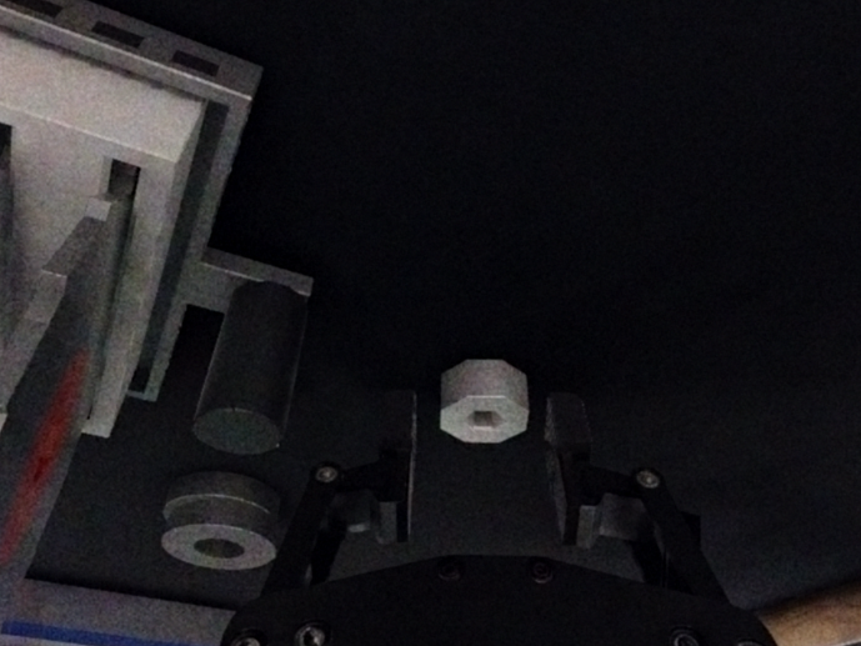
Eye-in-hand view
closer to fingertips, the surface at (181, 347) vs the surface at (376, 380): the surface at (376, 380)
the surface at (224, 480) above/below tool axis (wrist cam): 4.5 cm down
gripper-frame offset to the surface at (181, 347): 7.6 cm left, 1.8 cm up, 0.9 cm forward
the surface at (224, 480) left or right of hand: left
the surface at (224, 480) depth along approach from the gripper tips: 2.8 cm
